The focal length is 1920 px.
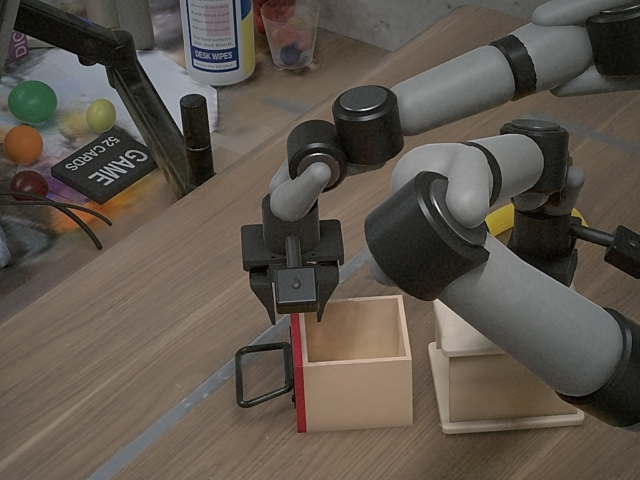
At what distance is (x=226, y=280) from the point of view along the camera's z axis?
2248 millimetres

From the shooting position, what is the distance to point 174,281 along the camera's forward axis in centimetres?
225.1

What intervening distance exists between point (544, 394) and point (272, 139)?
0.662 meters

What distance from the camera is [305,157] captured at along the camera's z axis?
185.3 centimetres

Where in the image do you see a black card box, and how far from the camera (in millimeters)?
[99,170], 2679 millimeters

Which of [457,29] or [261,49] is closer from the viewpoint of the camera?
[457,29]

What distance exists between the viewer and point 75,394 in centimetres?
208.4

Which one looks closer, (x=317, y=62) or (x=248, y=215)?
(x=248, y=215)

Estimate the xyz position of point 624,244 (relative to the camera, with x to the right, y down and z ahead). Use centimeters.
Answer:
(29.8, 0.4, 187.9)

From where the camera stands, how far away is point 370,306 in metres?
2.062

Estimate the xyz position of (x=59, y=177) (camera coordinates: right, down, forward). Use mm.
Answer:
(-365, -87, 2685)

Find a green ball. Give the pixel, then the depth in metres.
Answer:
(26,95), 2.790 metres

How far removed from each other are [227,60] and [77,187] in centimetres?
34.8

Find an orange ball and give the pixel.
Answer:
[29,144]

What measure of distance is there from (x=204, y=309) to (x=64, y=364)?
0.586 ft

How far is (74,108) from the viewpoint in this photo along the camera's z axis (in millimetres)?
2854

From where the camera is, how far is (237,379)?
203.7cm

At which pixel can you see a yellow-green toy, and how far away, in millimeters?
(95,114), 2763 millimeters

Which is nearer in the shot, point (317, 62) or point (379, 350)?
point (379, 350)

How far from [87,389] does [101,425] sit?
67 millimetres

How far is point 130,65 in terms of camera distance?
267.6 cm
